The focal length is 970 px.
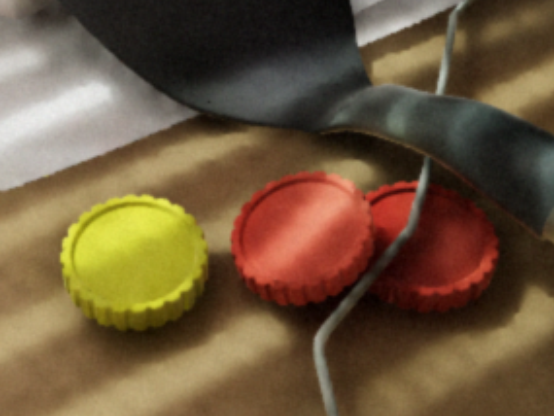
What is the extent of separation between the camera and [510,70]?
0.889ft

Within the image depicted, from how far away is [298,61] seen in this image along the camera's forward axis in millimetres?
263

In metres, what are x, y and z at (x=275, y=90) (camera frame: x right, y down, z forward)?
(-0.001, -0.031, 0.256)

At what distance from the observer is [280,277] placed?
20.8 cm

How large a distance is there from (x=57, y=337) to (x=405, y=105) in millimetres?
96

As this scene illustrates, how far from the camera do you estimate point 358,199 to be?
216 millimetres

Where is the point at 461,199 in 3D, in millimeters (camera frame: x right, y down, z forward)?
(42, -2, 227)

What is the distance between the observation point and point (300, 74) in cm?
26.0

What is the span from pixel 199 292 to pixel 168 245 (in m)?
0.013

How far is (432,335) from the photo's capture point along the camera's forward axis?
0.690 feet

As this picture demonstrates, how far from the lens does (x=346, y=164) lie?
24.4 centimetres

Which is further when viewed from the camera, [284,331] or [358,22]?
[358,22]

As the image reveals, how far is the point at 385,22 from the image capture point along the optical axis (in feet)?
0.913

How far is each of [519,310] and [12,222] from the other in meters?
0.117

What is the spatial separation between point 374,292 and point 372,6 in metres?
0.103
